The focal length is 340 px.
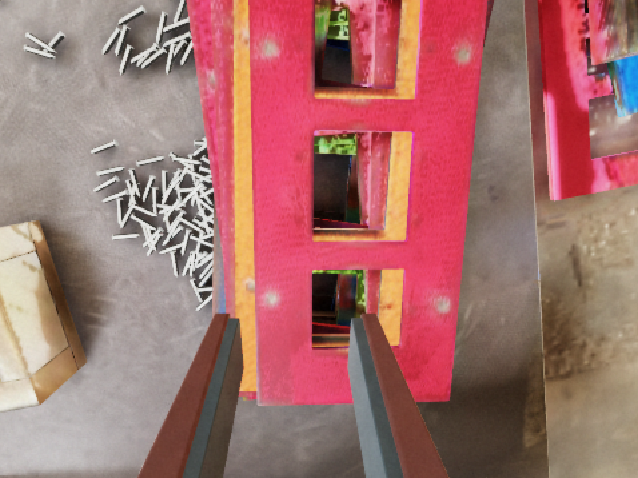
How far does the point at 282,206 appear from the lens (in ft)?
0.419

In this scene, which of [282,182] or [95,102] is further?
[95,102]

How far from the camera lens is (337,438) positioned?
207 mm

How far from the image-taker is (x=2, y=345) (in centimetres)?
14.4

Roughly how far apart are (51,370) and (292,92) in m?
0.173

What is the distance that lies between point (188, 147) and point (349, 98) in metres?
0.088

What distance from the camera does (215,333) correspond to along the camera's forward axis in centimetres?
9.0

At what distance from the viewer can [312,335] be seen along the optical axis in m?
0.143

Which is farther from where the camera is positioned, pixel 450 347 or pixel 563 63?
pixel 563 63

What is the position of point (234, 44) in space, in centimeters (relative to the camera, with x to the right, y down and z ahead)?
(-3.0, -6.8, 11.7)

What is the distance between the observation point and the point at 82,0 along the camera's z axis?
152mm

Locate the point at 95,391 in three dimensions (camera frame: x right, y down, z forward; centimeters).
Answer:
(-12.9, 8.8, 19.2)

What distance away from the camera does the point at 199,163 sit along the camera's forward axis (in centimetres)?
16.7

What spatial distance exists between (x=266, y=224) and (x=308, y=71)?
0.186ft

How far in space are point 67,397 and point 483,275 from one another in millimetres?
246

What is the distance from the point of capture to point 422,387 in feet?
0.489

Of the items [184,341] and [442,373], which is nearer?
[442,373]
